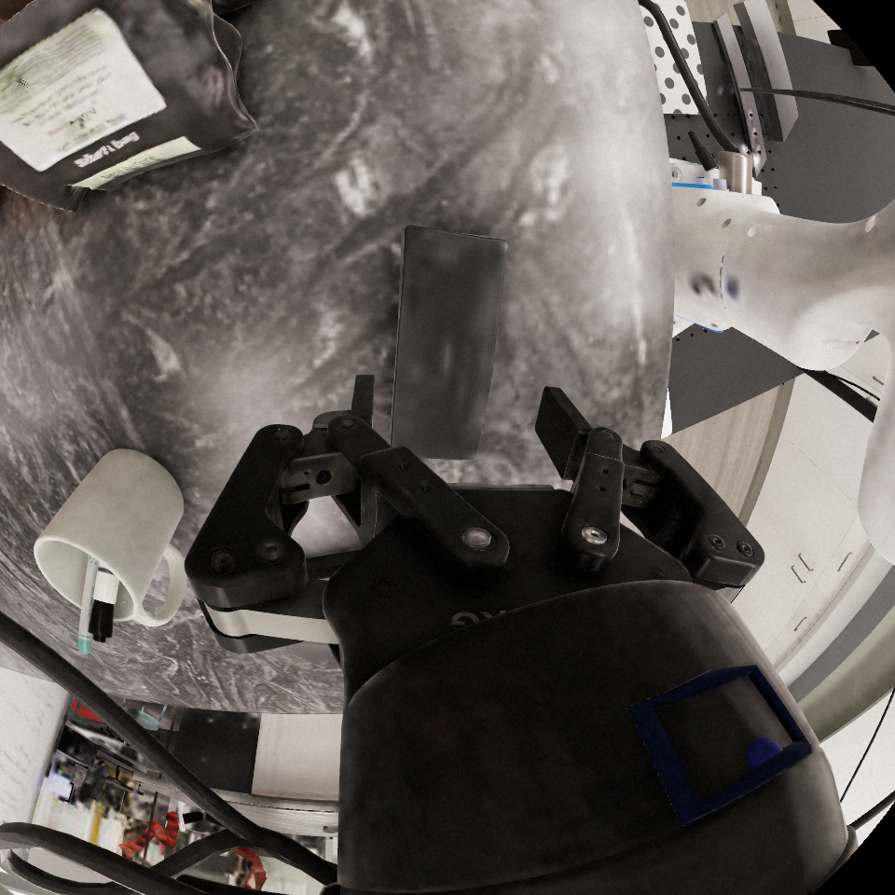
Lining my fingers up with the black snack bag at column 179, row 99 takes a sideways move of 11 centimeters to the left.
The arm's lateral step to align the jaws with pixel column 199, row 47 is 10 centimeters to the left.
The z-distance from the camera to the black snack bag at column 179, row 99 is 11 centimeters.
